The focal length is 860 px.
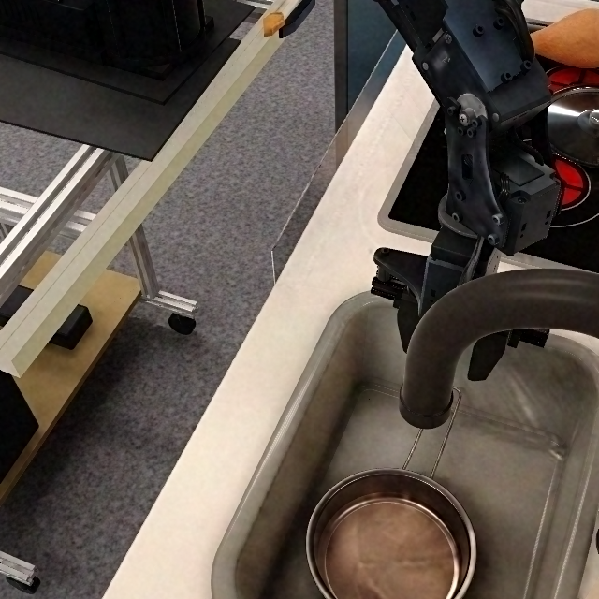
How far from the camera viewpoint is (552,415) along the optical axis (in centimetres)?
55.5

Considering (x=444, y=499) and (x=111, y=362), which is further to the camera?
(x=111, y=362)

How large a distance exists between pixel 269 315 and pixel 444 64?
9.12 inches

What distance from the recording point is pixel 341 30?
99.3 centimetres

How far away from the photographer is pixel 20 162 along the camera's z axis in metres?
1.62

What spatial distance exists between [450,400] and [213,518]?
152mm

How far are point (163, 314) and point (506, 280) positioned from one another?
1086 mm

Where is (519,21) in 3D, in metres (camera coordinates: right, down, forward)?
(0.094, -0.118, 0.365)

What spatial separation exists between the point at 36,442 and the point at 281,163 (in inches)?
27.75

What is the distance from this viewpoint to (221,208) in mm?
1524

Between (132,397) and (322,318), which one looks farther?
(132,397)

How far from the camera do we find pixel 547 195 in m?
0.39

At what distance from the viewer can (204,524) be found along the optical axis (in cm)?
47.2

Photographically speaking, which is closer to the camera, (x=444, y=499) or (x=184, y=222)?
(x=444, y=499)

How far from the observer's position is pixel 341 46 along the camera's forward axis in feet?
3.31

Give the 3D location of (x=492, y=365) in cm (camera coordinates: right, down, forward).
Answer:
(10.6, 3.6, 46.9)

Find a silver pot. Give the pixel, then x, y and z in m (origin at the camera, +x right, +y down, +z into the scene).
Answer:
(401, 527), at (0.064, 0.141, 0.531)

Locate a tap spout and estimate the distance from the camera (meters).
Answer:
(462, 310), 0.348 meters

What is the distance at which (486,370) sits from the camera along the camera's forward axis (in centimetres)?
47.5
